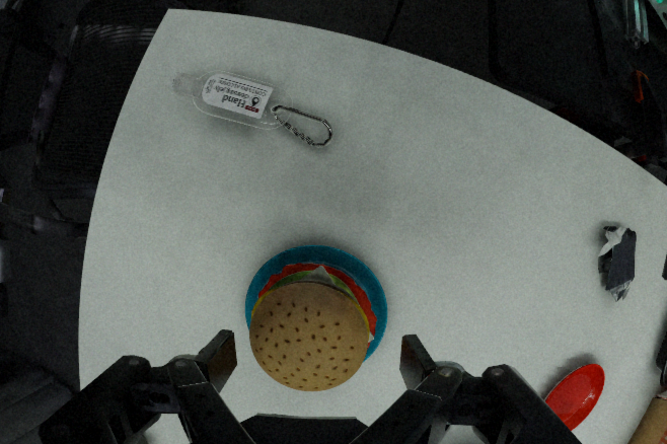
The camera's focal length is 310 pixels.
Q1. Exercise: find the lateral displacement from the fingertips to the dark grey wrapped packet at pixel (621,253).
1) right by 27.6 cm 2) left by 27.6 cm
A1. 1

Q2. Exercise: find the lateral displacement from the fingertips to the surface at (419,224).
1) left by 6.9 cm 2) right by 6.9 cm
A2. 2

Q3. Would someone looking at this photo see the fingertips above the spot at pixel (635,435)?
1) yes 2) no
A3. 1

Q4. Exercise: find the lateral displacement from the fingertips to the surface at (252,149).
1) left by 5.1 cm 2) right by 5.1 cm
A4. 1

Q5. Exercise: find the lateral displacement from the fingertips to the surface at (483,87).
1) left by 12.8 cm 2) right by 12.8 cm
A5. 2

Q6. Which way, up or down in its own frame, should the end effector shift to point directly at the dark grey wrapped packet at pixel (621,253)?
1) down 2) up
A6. 2

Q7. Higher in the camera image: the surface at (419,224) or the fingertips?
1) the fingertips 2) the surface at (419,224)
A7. 2

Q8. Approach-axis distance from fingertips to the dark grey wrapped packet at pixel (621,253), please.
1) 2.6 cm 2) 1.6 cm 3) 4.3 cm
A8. 3

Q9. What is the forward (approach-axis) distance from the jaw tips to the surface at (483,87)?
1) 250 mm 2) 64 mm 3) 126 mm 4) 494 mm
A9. 2

